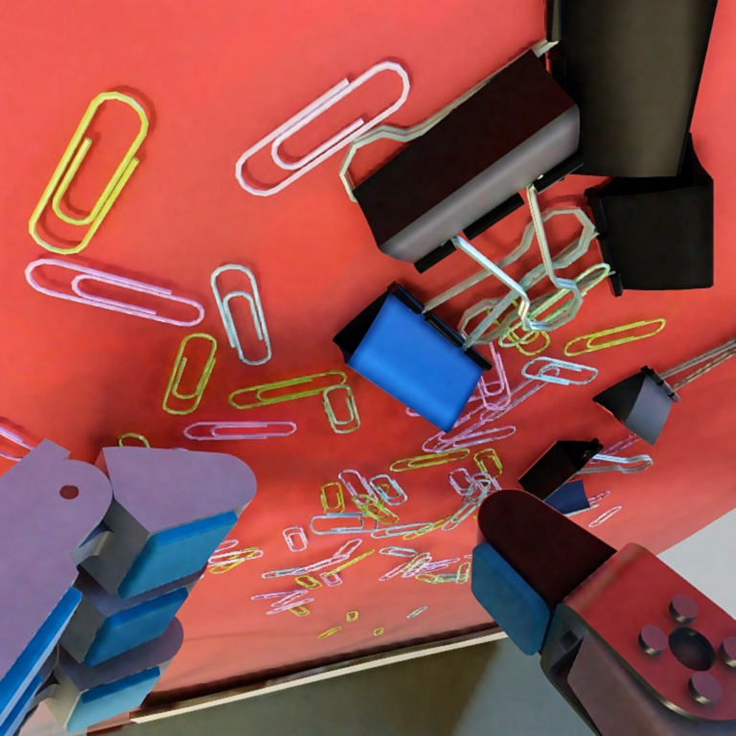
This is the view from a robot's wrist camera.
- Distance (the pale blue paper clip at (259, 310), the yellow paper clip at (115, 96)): 4.1 centimeters
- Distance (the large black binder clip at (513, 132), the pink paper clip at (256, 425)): 8.7 centimeters
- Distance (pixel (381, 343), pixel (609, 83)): 5.3 centimeters
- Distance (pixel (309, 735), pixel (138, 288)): 58.9 centimeters
